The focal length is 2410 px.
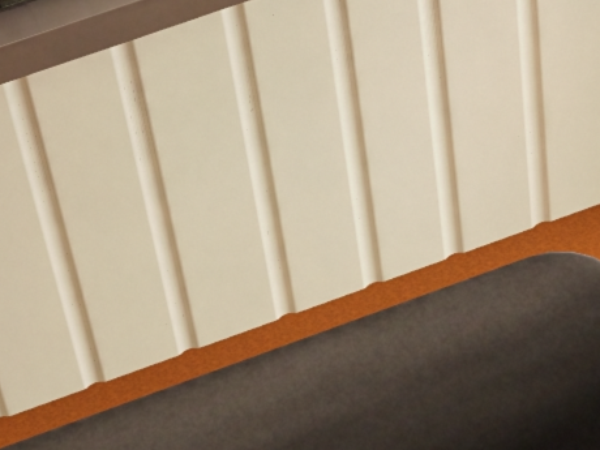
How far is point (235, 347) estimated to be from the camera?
2069mm

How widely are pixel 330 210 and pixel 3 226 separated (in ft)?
0.94

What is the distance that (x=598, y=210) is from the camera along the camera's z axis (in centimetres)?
213.3

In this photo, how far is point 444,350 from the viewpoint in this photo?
57.21 inches

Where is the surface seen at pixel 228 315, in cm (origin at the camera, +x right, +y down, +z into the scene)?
(-6.1, 7.7, 205.9)

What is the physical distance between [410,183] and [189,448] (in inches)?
25.69

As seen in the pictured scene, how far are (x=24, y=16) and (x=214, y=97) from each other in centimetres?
63.2

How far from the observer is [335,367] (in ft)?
4.77

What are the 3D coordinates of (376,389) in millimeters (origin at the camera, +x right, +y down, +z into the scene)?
(45, 98, 1438)

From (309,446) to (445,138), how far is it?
2.126 feet

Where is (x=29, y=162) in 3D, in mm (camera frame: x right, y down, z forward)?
(-210, -49, 1868)

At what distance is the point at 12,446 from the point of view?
1443 mm

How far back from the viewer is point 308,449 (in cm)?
141.2

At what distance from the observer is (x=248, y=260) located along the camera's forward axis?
2.02 metres

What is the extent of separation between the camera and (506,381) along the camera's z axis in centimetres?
143.1

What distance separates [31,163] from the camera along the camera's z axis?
187.1 cm
